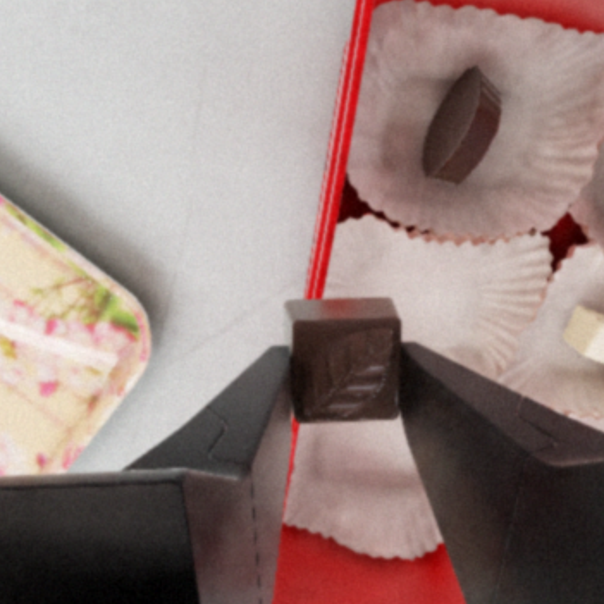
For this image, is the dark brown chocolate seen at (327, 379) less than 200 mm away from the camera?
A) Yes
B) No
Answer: A
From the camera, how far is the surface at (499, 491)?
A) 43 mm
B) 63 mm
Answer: B
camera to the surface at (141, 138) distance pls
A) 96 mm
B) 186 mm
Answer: B
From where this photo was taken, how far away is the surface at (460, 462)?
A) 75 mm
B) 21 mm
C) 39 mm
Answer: A
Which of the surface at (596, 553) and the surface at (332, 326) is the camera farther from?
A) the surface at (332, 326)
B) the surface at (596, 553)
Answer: A
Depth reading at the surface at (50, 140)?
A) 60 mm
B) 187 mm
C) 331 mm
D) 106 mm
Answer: B
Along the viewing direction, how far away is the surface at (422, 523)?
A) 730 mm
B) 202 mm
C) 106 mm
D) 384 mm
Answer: B
